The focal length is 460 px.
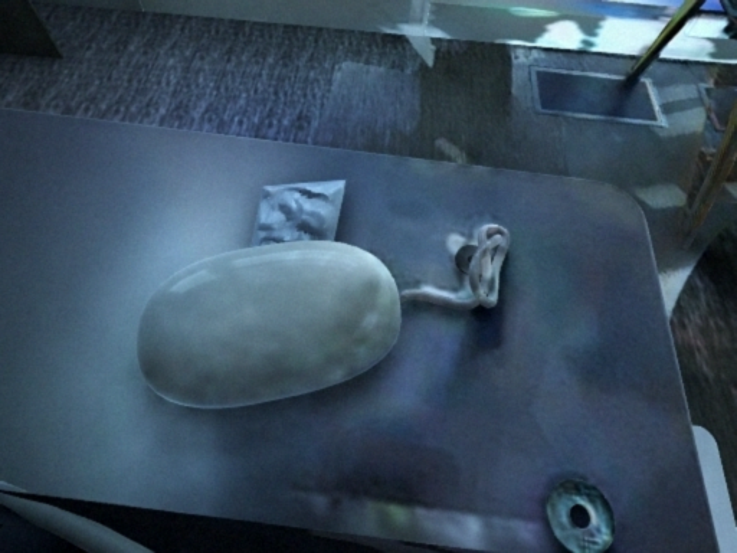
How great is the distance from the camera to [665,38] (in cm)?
139.2

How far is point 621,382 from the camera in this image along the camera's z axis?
163 millimetres

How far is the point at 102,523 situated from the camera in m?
0.123

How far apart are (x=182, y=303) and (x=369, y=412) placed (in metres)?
0.070

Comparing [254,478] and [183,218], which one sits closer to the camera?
[254,478]

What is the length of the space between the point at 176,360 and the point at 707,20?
1707mm

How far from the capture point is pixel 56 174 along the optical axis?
19.2 cm

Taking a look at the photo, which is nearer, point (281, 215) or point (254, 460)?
point (254, 460)

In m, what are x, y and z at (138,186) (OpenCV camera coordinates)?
(-0.097, -0.038, 0.192)

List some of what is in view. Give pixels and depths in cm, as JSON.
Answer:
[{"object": "white mouse", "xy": [320, 323], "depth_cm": 13.7}, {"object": "lounge chair", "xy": [711, 25], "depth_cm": 129.6}, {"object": "washer", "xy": [570, 539], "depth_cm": 13.6}]

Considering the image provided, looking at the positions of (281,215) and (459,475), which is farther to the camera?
(281,215)

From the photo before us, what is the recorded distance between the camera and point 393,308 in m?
0.151

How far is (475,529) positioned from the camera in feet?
0.454

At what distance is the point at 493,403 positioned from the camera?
0.157m

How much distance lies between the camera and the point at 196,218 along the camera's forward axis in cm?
18.6

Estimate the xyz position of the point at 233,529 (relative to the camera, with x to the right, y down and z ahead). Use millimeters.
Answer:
(-37, 69, 124)

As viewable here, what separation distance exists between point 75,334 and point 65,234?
45 millimetres

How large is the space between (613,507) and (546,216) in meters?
0.112
